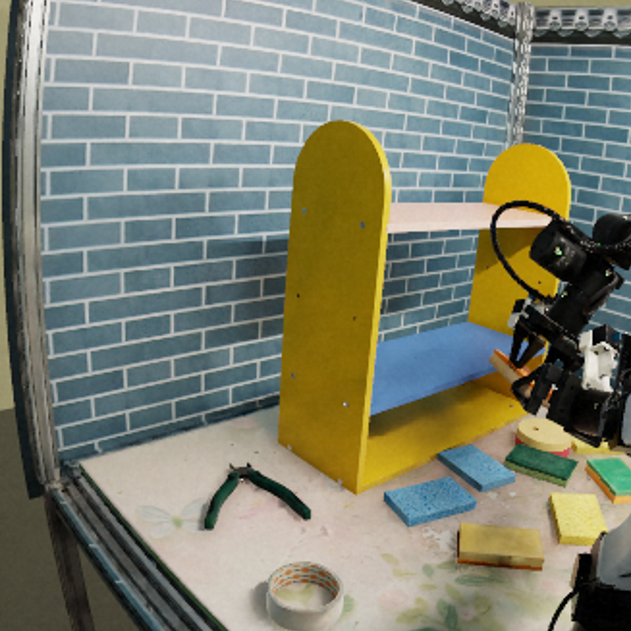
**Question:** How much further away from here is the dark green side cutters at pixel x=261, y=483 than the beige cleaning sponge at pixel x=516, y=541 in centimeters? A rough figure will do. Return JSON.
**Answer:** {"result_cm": 14}

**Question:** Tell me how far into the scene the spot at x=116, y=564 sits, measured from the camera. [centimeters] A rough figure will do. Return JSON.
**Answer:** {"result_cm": 78}

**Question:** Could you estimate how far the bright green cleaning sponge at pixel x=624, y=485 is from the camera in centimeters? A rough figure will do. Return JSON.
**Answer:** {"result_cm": 91}

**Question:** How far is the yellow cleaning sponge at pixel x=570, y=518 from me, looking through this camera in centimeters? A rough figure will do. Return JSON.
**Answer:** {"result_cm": 83}

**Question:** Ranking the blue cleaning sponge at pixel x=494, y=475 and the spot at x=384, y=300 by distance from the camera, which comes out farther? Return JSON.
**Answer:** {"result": "spot at x=384, y=300"}

